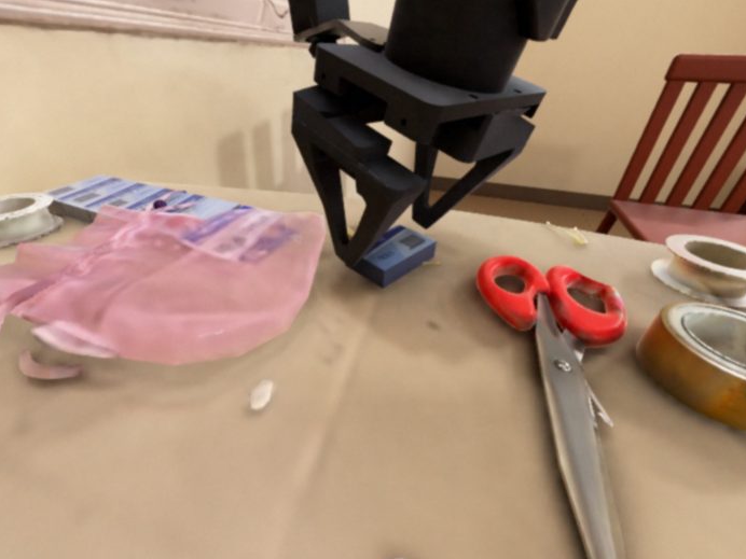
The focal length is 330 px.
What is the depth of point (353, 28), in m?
0.156
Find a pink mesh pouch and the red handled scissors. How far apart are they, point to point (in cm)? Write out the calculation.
Pink mesh pouch: pixel (199, 265), depth ≈ 17.6 cm
Red handled scissors: pixel (571, 400), depth ≈ 12.3 cm
Gap in the image plane ≈ 17.3 cm
Depth gap = 17.6 − 12.3 = 5.3 cm
Distance = √(gap in the image plane² + depth gap²) = √(17.3² + 5.3²) = 18.1 cm
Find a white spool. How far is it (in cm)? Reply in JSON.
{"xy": [724, 270], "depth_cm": 17.9}
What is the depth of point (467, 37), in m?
0.118
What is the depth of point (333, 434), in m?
0.118
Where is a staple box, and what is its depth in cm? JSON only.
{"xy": [66, 190], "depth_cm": 27.9}
